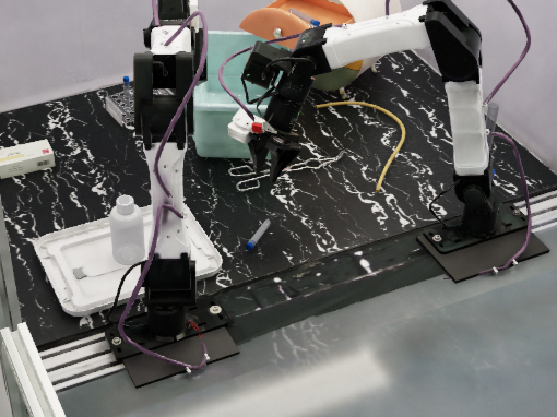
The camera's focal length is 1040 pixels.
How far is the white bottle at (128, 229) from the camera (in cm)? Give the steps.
Physical span ≈ 5.9 cm
Opposite edges: (110, 231), (144, 228)
Apparent span = √((144 − 110)² + (231 − 228)²) = 34 px
Depth = focal length × physical span / apparent span = 1040 × 5.9 / 34 = 180.5 cm
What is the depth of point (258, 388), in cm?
163.9
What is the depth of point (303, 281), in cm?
183.5
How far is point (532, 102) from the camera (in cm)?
210.6
